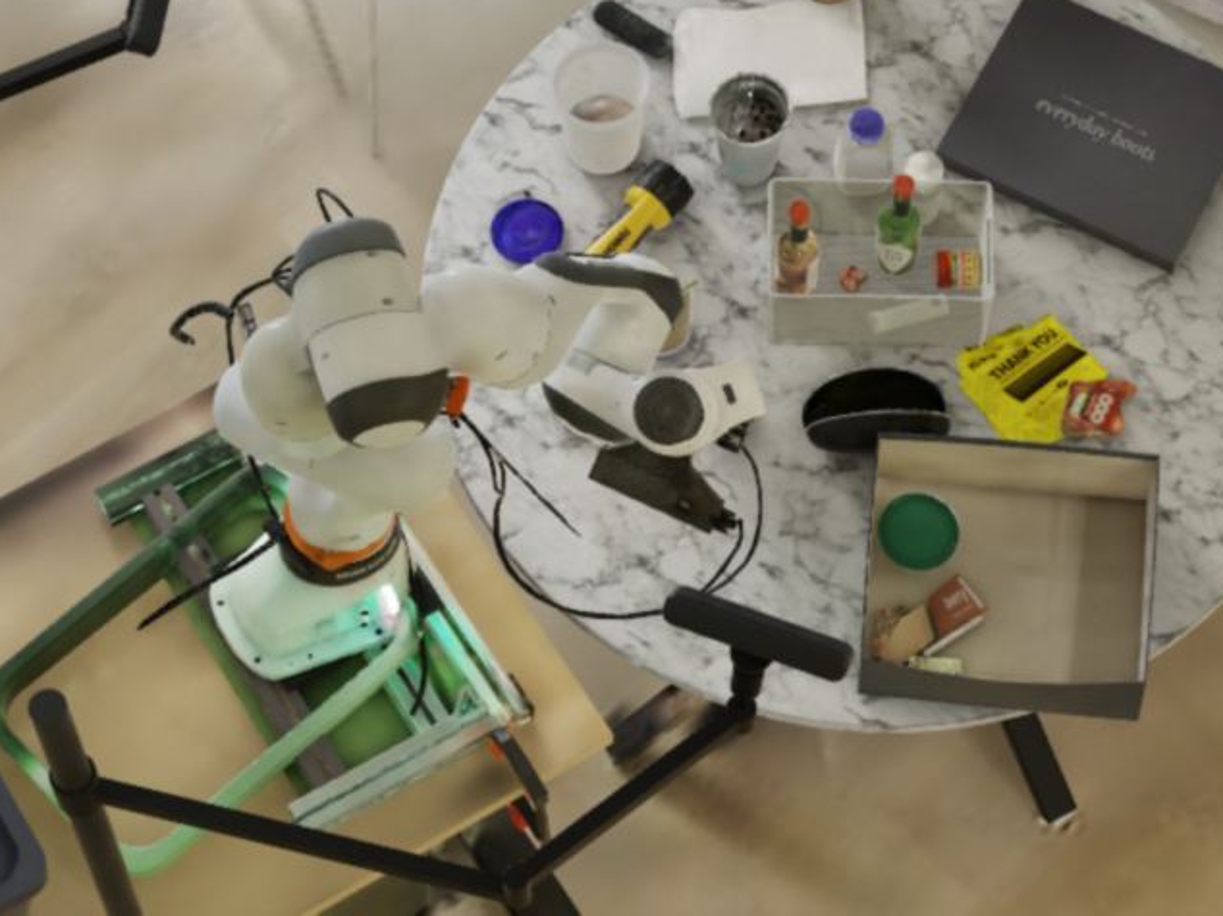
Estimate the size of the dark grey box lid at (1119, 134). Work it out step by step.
Physical size: about 30.8 cm
Edges: (982, 71), (1220, 181)
Apparent size = sqrt((1220 - 982)^2 + (181 - 71)^2) = 262 px
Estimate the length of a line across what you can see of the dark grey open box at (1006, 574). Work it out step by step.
Physical size: about 31.6 cm
Edges: (866, 563), (1153, 587)
Apparent size = sqrt((1153 - 866)^2 + (587 - 563)^2) = 288 px
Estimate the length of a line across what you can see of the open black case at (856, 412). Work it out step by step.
Physical size: about 16.8 cm
Edges: (804, 427), (941, 390)
Apparent size = sqrt((941 - 804)^2 + (427 - 390)^2) = 142 px
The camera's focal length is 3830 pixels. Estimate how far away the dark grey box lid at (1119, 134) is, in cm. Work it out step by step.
Distance from the camera = focal length * physical size / apparent size = 3830 * 30.8 / 262 = 450.2 cm
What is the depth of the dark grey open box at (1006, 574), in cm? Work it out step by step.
Distance from the camera = focal length * physical size / apparent size = 3830 * 31.6 / 288 = 420.2 cm
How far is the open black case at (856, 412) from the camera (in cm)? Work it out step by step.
Distance from the camera = focal length * physical size / apparent size = 3830 * 16.8 / 142 = 453.1 cm
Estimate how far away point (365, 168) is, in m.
5.388
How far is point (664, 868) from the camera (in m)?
4.879
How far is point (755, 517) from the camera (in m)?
4.312
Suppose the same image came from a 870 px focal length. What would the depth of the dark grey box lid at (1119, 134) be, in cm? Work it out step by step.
Distance from the camera = focal length * physical size / apparent size = 870 * 30.8 / 262 = 102.3 cm
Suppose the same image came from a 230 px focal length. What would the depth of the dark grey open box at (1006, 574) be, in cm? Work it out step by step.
Distance from the camera = focal length * physical size / apparent size = 230 * 31.6 / 288 = 25.2 cm
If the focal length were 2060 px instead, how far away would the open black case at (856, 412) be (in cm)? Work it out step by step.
Distance from the camera = focal length * physical size / apparent size = 2060 * 16.8 / 142 = 243.7 cm
